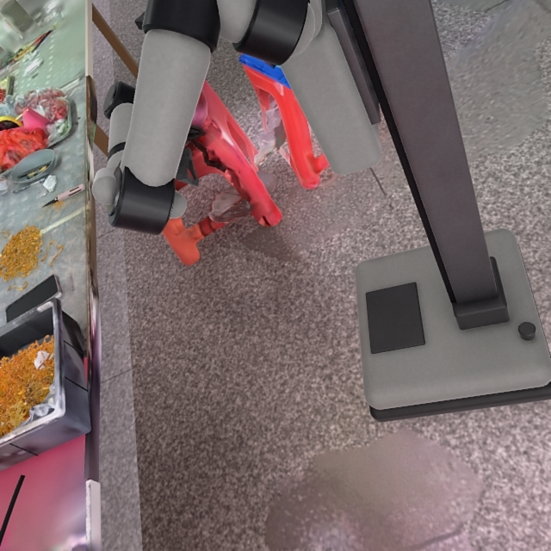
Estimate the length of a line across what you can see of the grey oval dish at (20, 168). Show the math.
Actual span ≈ 16.0 cm
Opposite edges: (11, 177), (54, 155)
Span in pixels = √((54 - 11)² + (177 - 155)²) = 48 px
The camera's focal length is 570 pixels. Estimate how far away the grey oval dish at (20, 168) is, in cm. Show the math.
Depth = focal length × actual span / span in pixels = 570 × 16.0 / 48 = 190.0 cm
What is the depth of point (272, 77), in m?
1.958
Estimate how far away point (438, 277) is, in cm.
160.9
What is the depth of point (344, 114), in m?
0.908
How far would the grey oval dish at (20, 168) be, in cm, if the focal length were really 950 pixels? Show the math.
Depth = focal length × actual span / span in pixels = 950 × 16.0 / 48 = 316.7 cm
